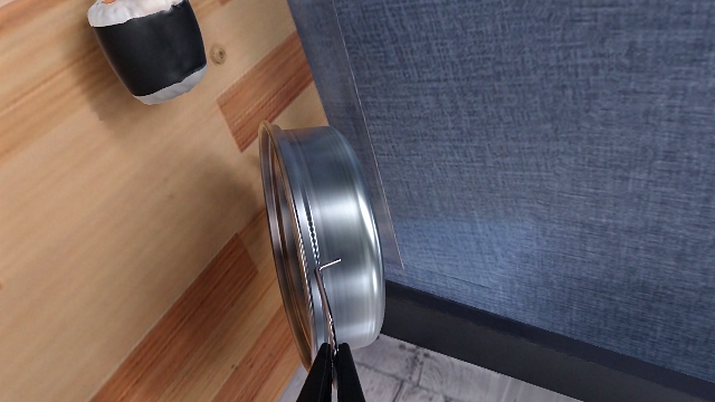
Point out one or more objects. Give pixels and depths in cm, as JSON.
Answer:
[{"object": "sushi", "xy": [155, 47], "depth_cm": 16.6}, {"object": "silver metal pot", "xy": [340, 255], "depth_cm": 16.6}]

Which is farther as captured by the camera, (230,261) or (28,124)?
(230,261)

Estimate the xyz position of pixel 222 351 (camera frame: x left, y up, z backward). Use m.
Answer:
(0.066, -0.074, -0.260)

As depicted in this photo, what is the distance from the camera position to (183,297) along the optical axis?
23.3 centimetres

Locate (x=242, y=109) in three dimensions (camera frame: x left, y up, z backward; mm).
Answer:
(53, 42, -245)

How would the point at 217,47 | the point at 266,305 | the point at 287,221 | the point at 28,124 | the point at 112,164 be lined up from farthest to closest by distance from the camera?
1. the point at 266,305
2. the point at 287,221
3. the point at 217,47
4. the point at 112,164
5. the point at 28,124

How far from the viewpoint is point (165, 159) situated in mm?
213

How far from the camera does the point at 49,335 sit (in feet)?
0.602

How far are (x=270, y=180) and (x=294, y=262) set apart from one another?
4.1cm

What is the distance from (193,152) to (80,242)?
5.9 centimetres

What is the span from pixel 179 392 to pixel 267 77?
0.152 meters

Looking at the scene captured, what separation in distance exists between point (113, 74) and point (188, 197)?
5.9 cm

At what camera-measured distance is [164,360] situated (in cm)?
22.9

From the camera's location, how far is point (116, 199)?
0.197 meters

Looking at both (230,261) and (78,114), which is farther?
(230,261)

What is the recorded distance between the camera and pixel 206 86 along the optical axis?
8.84 inches

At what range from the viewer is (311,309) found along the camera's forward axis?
162 mm

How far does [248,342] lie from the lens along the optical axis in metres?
0.276
